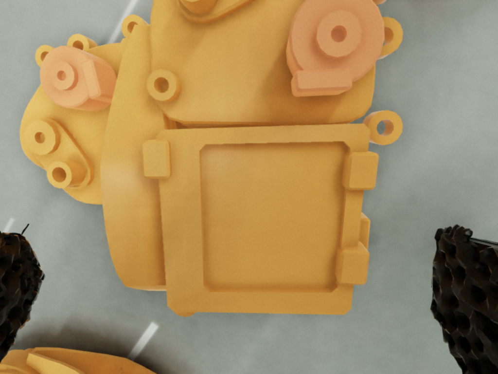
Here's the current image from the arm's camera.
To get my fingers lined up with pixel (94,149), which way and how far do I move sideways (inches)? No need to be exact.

2 in left

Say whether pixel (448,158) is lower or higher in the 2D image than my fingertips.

higher

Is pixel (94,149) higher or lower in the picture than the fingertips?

higher

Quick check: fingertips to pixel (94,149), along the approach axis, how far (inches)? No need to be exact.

2 in

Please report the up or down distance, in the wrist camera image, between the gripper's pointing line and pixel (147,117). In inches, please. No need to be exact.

1 in up

